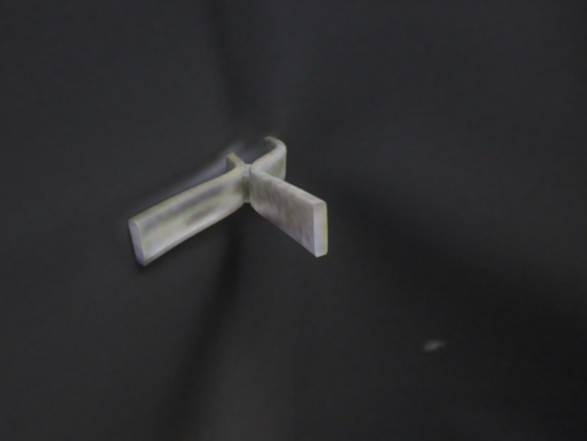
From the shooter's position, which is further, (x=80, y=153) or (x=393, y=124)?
(x=393, y=124)

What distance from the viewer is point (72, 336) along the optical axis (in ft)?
0.578

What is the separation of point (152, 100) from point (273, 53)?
0.285 feet

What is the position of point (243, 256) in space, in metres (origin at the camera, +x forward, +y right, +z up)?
(0.284, -0.034, -0.024)

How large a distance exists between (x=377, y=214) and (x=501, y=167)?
93 millimetres

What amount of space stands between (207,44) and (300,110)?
79 mm

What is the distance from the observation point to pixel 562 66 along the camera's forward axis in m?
0.249

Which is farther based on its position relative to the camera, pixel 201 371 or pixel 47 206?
pixel 201 371

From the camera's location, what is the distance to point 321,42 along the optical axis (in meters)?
0.244

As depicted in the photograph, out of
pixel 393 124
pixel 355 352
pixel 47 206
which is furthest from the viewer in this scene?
pixel 355 352

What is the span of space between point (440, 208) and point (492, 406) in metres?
0.264

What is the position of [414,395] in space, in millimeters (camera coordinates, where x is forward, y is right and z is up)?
(465, 136, -197)

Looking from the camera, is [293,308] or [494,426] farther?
[494,426]

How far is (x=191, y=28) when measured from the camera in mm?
192

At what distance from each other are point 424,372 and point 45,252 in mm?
397

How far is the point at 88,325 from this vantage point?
0.182 meters

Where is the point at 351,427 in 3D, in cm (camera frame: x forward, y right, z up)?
(51.7, 7.3, -25.9)

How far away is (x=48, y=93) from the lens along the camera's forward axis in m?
0.141

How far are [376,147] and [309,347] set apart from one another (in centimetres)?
22.7

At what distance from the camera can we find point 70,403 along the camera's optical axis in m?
0.187

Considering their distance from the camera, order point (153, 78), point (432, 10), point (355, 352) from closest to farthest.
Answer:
point (153, 78)
point (432, 10)
point (355, 352)

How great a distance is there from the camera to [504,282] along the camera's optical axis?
13.90 inches

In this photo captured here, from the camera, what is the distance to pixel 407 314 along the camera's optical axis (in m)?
0.390
